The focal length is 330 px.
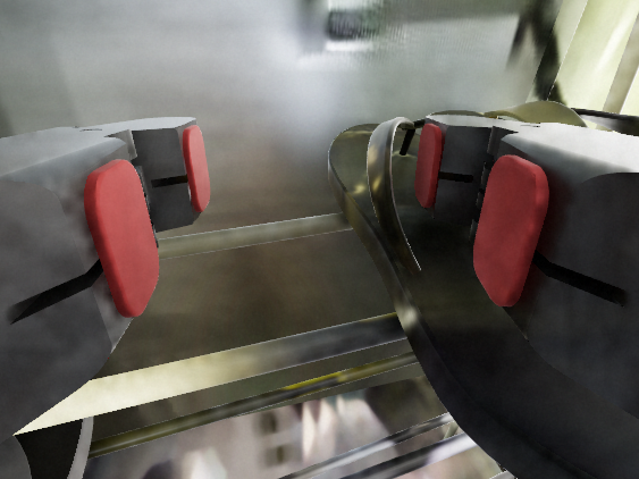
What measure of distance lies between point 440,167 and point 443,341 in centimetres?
6.7

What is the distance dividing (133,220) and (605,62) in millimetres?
458

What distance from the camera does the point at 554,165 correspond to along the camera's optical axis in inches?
2.55

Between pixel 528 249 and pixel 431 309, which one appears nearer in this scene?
pixel 528 249

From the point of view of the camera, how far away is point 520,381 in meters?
0.093

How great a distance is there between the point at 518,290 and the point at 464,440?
244 millimetres

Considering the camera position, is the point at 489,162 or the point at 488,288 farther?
the point at 489,162

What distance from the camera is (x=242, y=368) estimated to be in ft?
0.402

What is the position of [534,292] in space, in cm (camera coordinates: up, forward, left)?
(-1.1, 6.9, -4.5)

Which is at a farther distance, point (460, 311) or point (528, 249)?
point (460, 311)

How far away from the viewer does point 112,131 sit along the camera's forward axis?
99mm

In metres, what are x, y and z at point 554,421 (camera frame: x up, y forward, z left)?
(-0.047, 0.085, -0.061)

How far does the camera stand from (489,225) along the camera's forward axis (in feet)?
0.285

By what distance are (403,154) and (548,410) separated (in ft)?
0.638

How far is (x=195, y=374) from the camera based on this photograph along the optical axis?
119mm

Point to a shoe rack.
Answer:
(133, 391)

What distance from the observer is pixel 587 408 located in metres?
0.087

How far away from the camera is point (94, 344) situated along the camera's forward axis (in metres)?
0.065
